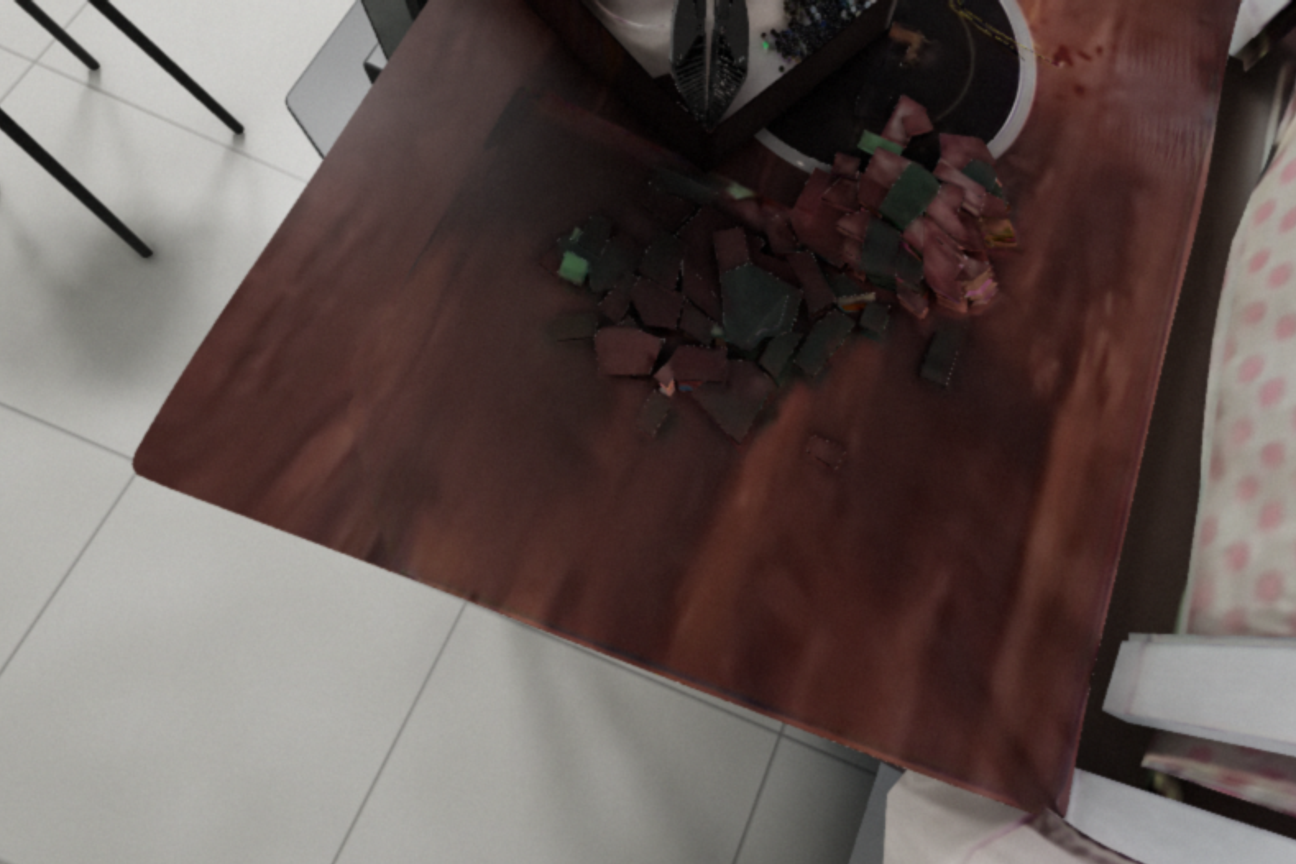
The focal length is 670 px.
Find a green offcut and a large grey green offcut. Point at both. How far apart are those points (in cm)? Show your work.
Green offcut: at (919, 183), depth ≈ 55.9 cm
Large grey green offcut: at (758, 298), depth ≈ 52.7 cm
Difference across the image ≈ 17.2 cm
Depth difference = 55.9 - 52.7 = 3.2 cm
Straight-line distance = sqrt(difference across the image^2 + depth difference^2) = sqrt(17.2^2 + 3.2^2) = 17.5 cm
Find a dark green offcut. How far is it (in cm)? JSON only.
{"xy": [877, 250], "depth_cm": 54.7}
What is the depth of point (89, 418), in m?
1.152
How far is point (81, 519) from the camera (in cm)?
111.5
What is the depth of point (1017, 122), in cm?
61.7
